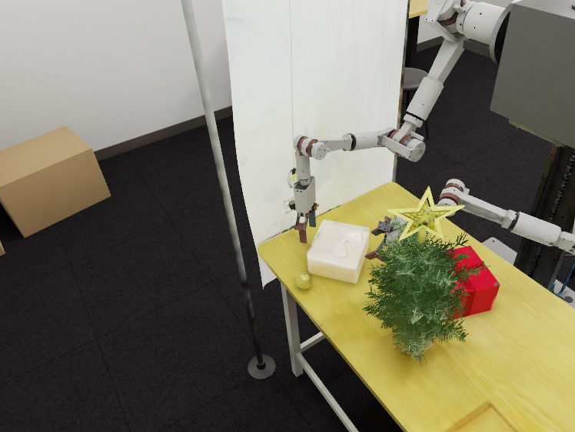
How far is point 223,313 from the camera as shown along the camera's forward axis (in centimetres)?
230.4

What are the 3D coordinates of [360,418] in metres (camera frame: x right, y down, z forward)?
(0.287, 0.797, 1.850)

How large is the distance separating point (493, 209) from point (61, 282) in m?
2.27

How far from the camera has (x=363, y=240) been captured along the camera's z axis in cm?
142.6

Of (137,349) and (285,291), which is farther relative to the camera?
(137,349)

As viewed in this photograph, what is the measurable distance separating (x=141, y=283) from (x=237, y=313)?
576 mm

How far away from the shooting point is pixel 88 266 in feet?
8.64

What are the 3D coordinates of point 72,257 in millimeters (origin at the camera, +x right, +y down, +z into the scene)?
(-1219, 236, 2702)

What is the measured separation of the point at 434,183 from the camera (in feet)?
9.69

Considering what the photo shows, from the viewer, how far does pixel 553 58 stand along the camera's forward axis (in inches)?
40.56

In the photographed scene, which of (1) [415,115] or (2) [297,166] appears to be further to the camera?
(1) [415,115]

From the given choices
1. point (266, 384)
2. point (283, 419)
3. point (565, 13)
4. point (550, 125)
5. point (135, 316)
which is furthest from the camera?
point (135, 316)

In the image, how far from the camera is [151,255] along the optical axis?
2.66 metres

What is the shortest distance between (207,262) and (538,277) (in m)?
1.62

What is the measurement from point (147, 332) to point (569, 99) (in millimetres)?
1963

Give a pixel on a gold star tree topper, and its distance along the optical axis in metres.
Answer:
(437, 215), 0.936 metres

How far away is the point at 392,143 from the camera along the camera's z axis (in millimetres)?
1421

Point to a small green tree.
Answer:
[425,301]

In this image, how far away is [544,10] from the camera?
100.9 cm

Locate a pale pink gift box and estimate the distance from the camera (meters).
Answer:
(337, 251), 1.398 meters
